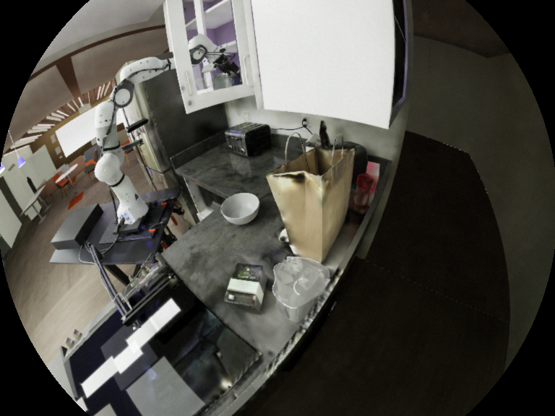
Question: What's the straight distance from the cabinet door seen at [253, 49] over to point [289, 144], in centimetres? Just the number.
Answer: 93.4

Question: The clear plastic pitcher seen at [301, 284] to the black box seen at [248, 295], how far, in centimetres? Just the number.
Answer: 16.9

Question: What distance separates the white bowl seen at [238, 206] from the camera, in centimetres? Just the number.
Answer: 89.7

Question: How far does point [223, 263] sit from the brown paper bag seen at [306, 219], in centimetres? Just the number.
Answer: 35.2

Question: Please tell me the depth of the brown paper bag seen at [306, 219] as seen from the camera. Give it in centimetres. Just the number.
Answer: 56.0

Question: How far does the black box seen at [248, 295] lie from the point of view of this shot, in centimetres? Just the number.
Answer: 48.5

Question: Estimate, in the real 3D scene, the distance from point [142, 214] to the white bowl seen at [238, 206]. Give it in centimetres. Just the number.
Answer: 53.9

